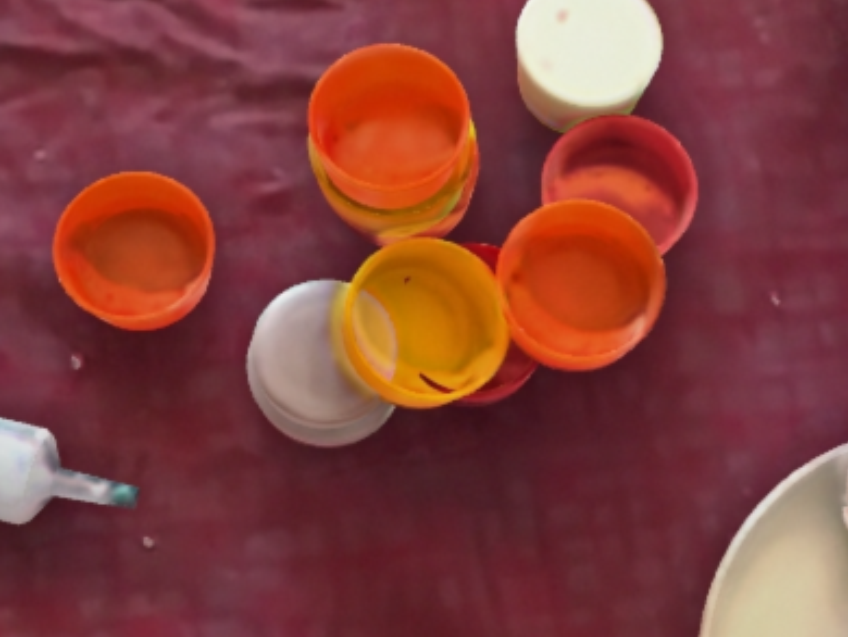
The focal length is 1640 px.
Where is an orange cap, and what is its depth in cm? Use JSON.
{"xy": [570, 298], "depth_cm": 30.8}
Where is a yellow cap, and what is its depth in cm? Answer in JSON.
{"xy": [464, 325], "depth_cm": 30.9}
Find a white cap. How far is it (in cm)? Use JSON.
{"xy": [616, 53], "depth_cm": 31.9}
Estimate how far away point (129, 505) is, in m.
0.297
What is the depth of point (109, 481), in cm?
29.8
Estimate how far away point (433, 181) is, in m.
0.286
